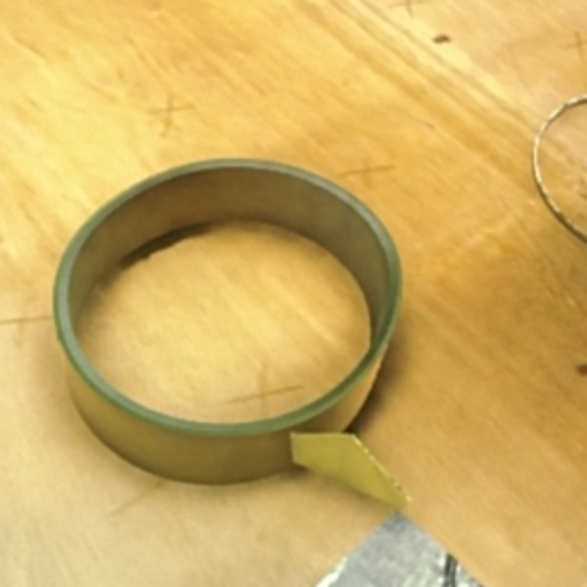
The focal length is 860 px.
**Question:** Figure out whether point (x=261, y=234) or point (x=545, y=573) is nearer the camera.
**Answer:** point (x=545, y=573)

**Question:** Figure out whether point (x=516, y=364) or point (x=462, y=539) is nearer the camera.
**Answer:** point (x=462, y=539)

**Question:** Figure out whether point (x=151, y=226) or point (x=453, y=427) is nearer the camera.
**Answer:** point (x=453, y=427)

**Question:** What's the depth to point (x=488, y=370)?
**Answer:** 0.219 m

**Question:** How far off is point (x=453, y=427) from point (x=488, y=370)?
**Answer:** 0.020 m

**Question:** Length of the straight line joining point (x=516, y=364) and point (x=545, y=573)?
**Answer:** 0.057 m

